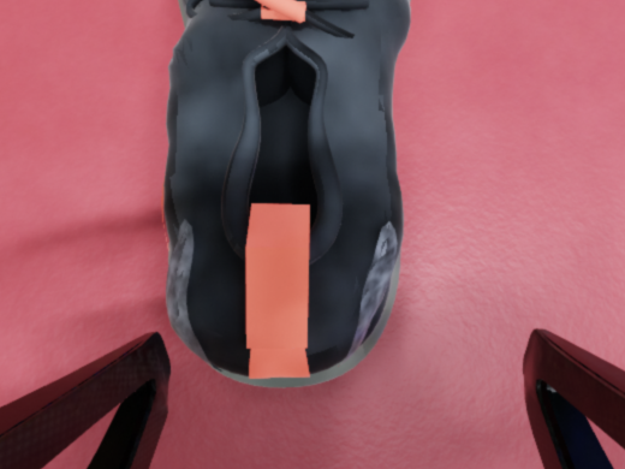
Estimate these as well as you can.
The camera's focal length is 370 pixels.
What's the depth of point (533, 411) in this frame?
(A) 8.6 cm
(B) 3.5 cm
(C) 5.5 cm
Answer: A
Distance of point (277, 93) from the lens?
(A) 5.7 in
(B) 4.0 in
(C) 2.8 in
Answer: A
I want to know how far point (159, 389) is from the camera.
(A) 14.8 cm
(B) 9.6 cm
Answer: B
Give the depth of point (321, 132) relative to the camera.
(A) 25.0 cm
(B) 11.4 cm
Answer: B
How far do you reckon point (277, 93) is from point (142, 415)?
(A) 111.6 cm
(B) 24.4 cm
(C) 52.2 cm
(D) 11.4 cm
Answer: D
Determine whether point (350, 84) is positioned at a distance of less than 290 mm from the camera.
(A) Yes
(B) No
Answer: A
